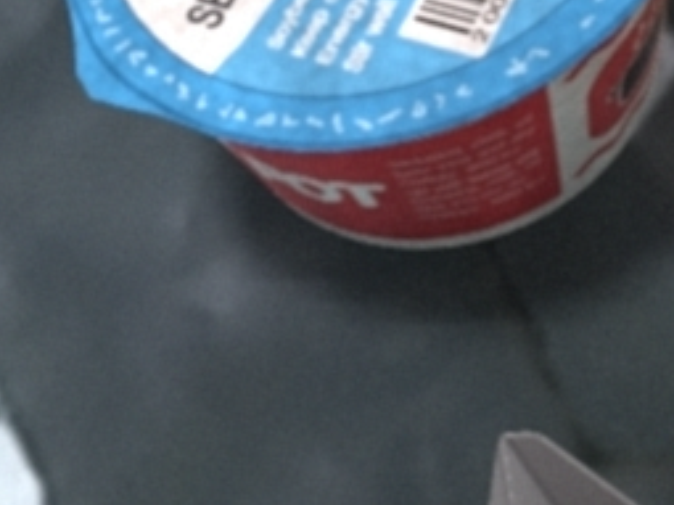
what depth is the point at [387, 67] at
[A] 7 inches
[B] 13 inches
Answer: [A]
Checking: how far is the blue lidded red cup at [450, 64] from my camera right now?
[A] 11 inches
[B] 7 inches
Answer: [B]
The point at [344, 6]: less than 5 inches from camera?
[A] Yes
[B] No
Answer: [B]
